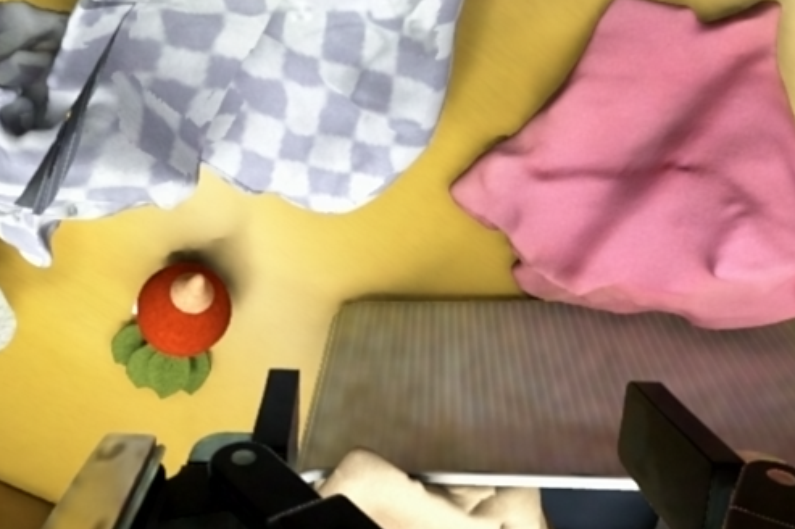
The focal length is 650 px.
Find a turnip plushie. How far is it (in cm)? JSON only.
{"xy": [184, 299], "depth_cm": 41.5}
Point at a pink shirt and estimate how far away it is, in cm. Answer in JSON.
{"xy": [687, 173], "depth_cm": 33.2}
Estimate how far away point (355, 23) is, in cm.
29.4
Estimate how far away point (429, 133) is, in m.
0.332
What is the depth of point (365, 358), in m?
0.410
